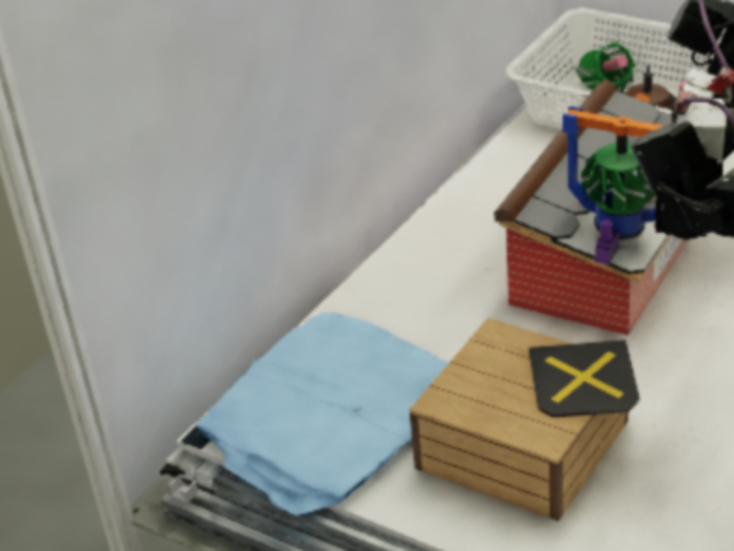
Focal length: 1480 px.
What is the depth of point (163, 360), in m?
1.91
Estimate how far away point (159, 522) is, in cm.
192.8
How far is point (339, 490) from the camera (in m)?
1.80
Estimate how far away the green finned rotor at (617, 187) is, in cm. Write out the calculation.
Actual span ≈ 9.4 cm
Opposite edges: (598, 149), (630, 213)
Span in the image = √((630 − 598)² + (213 − 149)²) = 72 px
Distance = focal length × actual span / span in the image = 1480 × 9.4 / 72 = 193.2 cm
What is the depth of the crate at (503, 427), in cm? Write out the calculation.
Actual span ≈ 22.2 cm
Opposite edges: (443, 370), (592, 473)
Span in the image = √((592 − 443)² + (473 − 370)²) = 181 px
Distance = focal length × actual span / span in the image = 1480 × 22.2 / 181 = 181.5 cm
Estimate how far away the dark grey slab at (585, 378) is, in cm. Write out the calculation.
Actual span ≈ 12.4 cm
Opposite edges: (532, 383), (635, 375)
Span in the image = √((635 − 532)² + (383 − 375)²) = 103 px
Distance = focal length × actual span / span in the image = 1480 × 12.4 / 103 = 178.2 cm
